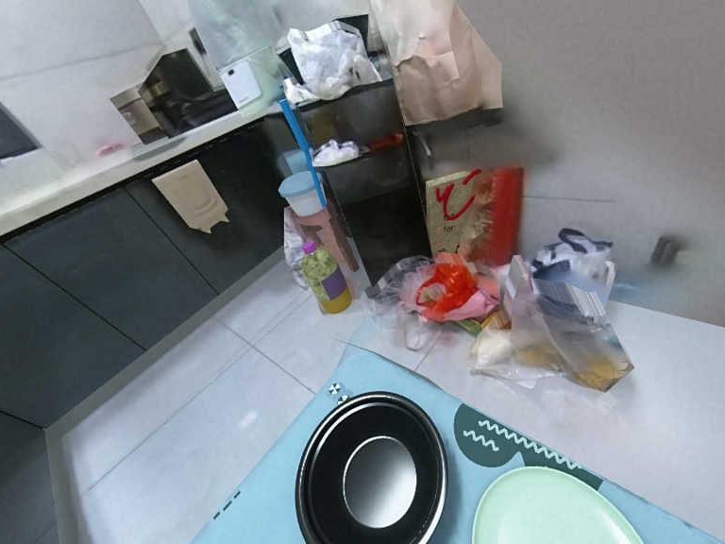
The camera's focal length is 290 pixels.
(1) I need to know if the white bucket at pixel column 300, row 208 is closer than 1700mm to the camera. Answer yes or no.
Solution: Yes.
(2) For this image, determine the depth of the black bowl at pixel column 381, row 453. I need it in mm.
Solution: Around 343mm.
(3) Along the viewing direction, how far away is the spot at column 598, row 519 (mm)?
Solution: Around 243mm.
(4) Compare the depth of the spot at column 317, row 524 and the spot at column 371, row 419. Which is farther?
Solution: The spot at column 371, row 419.
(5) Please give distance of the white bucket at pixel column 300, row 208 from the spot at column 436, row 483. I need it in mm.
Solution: Around 1066mm.
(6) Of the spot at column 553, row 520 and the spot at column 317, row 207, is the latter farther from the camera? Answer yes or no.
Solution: Yes.
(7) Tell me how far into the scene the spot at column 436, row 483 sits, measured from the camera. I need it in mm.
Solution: Around 276mm.
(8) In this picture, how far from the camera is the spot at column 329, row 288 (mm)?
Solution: Around 1141mm.
